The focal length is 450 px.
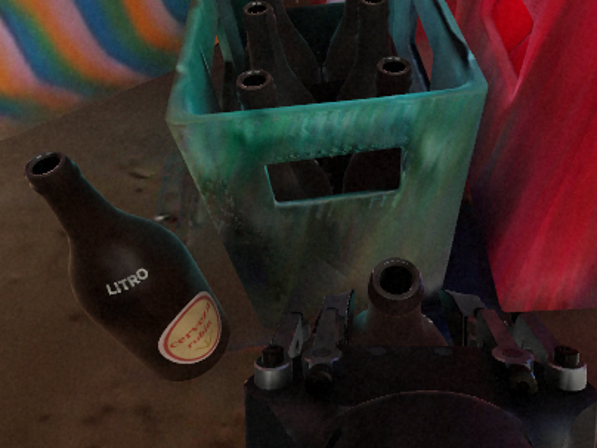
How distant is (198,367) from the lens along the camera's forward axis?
475 millimetres

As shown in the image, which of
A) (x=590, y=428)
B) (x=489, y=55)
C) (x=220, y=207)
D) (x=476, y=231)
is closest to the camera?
(x=590, y=428)

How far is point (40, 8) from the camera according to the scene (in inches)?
17.80

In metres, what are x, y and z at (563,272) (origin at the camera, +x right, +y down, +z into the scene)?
(0.262, 0.049, 0.412)

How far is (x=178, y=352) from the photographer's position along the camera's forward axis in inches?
17.23

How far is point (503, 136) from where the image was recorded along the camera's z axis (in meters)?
0.438

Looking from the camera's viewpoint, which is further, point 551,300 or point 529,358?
point 551,300

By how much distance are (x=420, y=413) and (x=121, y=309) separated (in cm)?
32.7

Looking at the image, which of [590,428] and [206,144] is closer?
[590,428]

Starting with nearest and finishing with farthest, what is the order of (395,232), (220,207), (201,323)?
1. (220,207)
2. (395,232)
3. (201,323)

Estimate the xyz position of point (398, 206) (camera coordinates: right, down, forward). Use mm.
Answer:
(81, -14, 351)

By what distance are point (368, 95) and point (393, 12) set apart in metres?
0.168

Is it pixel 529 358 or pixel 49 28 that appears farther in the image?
pixel 49 28

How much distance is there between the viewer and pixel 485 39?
1.574ft

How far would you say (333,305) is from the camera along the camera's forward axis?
18.9 centimetres

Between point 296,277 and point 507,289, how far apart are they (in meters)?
0.226

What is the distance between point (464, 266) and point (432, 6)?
29.5 cm

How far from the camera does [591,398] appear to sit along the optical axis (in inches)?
4.11

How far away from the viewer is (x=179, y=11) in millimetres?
527

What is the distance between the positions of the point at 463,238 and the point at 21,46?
0.518m

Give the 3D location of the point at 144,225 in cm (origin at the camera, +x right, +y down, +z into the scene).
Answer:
(-11.8, 0.1, 37.5)

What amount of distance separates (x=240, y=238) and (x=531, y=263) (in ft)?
0.884

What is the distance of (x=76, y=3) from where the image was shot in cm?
46.1
